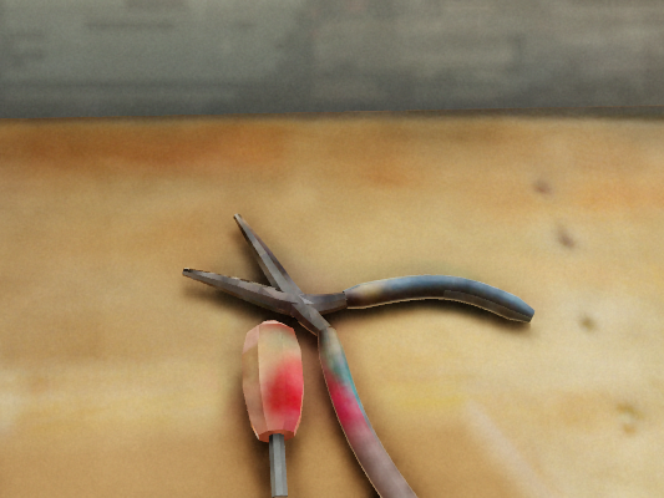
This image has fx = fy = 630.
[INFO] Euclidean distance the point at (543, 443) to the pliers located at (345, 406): 7.9 centimetres
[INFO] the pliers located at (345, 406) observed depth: 23.8 centimetres
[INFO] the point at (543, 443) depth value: 24.3 centimetres
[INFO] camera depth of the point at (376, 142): 33.8 centimetres
